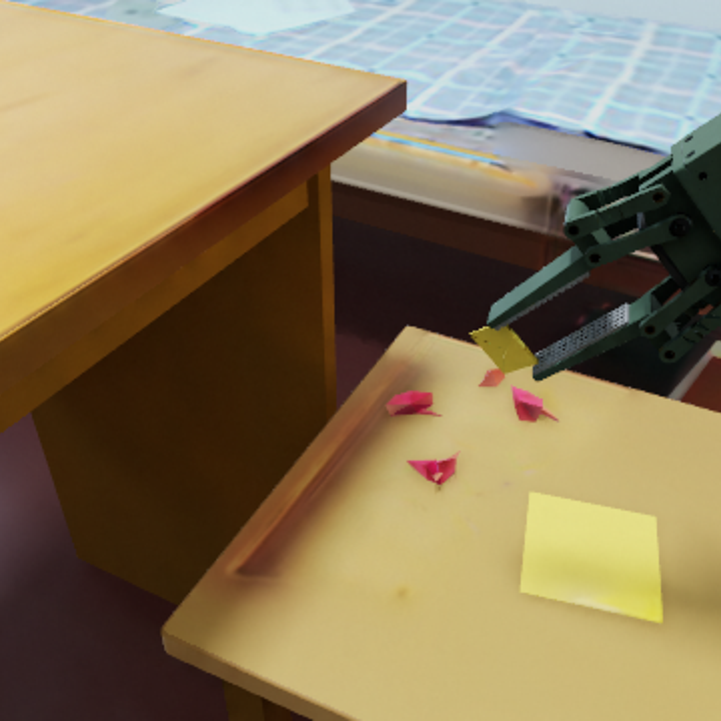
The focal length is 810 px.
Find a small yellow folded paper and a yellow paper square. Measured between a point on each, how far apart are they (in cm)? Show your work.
Small yellow folded paper: at (507, 343), depth: about 49.9 cm
Yellow paper square: at (583, 549), depth: about 61.0 cm
Offset in the image plane: about 16.8 cm
Depth offset = 61.0 - 49.9 = 11.1 cm
Straight-line distance = sqrt(offset in the image plane^2 + depth offset^2) = sqrt(16.8^2 + 11.1^2) = 20.1 cm
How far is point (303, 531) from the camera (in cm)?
61.6
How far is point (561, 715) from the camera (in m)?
0.51
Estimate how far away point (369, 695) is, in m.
0.51
